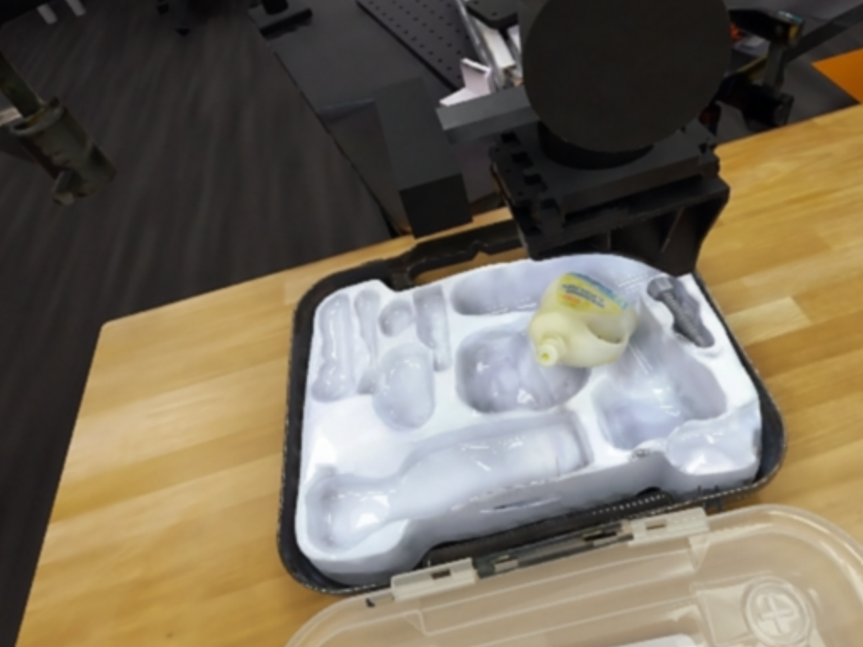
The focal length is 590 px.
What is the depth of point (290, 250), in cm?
163.0
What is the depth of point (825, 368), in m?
0.385
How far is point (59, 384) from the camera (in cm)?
143.8
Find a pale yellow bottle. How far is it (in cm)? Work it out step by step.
Location: (562, 329)
Endpoints: (539, 306), (621, 353)
Size in pixels = sqrt((621 - 539)^2 + (353 - 306)^2) = 95 px
True size: about 5.6 cm
Depth = focal length * true size / size in pixels = 590 * 5.6 / 95 = 34.8 cm
